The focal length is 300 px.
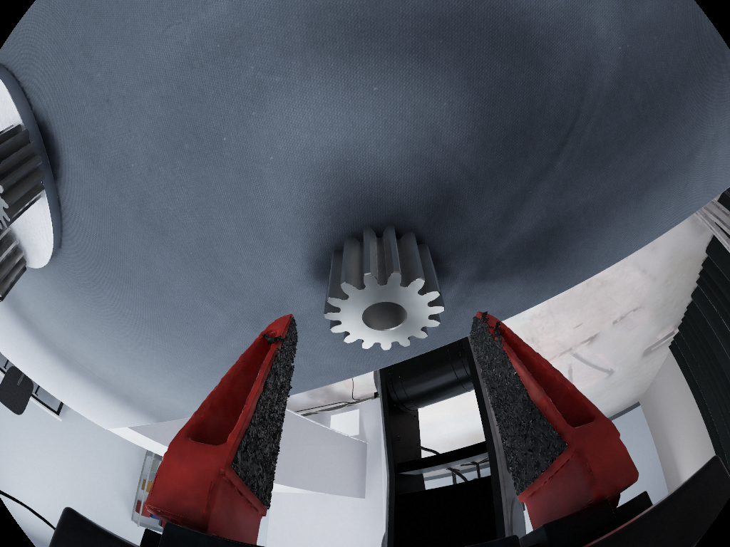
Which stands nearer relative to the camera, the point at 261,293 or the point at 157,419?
the point at 261,293

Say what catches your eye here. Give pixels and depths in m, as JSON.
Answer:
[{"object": "gear", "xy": [380, 297], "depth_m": 0.094}]

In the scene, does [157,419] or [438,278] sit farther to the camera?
[157,419]

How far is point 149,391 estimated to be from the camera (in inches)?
9.06

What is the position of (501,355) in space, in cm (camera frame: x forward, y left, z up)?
(7.7, -4.0, -2.4)

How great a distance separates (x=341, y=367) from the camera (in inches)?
6.81

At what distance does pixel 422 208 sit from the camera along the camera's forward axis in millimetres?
101

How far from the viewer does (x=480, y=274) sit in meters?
0.122

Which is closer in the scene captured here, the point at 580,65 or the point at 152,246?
the point at 580,65

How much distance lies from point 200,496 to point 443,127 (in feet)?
0.355

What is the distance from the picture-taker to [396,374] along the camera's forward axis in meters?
0.478

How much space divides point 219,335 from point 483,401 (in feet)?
1.173

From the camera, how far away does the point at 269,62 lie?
0.067m

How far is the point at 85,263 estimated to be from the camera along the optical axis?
11.6cm

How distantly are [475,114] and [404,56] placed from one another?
28mm

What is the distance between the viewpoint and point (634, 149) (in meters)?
0.077

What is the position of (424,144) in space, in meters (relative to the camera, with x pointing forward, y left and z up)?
(0.086, -0.019, 0.040)

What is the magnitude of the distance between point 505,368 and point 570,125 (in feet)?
0.277
